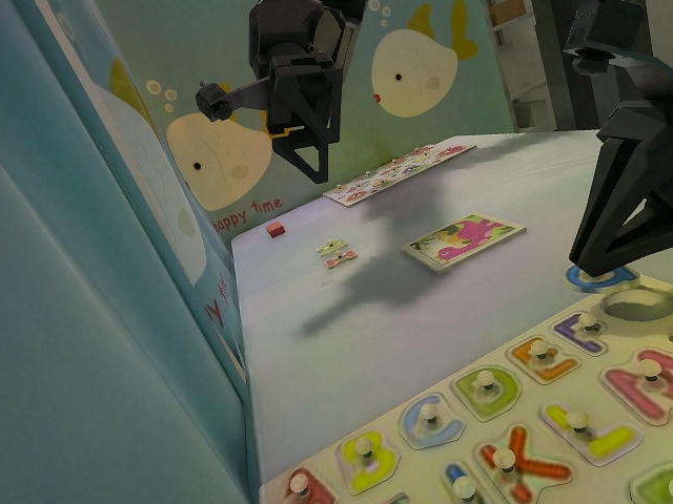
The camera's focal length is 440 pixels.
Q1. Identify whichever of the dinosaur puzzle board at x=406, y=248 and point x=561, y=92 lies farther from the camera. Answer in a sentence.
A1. Given the dinosaur puzzle board at x=406, y=248 and point x=561, y=92, the farther one from the lens is point x=561, y=92.

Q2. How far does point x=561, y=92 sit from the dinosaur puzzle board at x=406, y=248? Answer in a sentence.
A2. The vector from the dinosaur puzzle board at x=406, y=248 to point x=561, y=92 has a length of 46.2 centimeters.

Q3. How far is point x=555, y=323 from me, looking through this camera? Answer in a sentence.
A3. Point x=555, y=323 lies at roughly 28.3 centimeters from the camera.

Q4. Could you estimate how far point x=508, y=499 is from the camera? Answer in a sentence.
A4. Relative to the camera, point x=508, y=499 sits at a depth of 19.2 centimeters.

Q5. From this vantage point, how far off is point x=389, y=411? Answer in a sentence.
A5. The scene depth at point x=389, y=411 is 28.5 centimeters.

